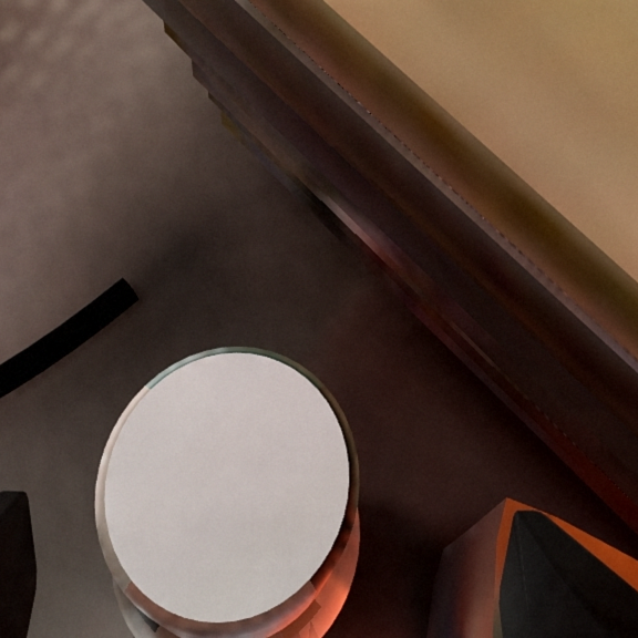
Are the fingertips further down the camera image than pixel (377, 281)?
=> Yes
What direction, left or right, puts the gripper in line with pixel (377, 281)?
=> Right
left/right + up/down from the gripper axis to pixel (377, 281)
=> 0.7 inches to the right; 0.6 inches down
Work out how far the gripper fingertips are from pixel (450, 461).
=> 3.3 inches
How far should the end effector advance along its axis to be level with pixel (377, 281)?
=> 3.7 inches
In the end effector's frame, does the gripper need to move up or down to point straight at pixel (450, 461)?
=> Down
